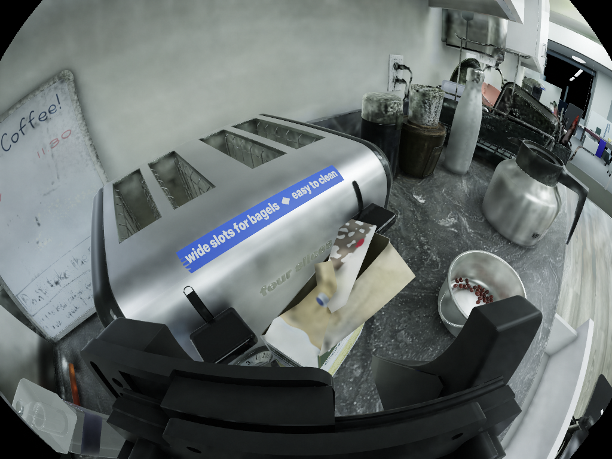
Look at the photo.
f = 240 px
What distance is the spot at x=426, y=204 from the camera at? Measure in mm. Just the number.
429
From the camera's point of view, which is nearer: the cardboard box @ x=319, y=322 or the bottle @ x=470, y=125?
cardboard box
Is the spot at x=392, y=242 in excess of 200 millimeters from the lens? Return a boolean.
true
Does the silver coffee carafe @ x=510, y=193 lie farther from the camera than the spot at x=357, y=292? Return a boolean.
true
Which is nearest the camera out of the spot at x=266, y=219 and the spot at x=470, y=80?
spot at x=266, y=219
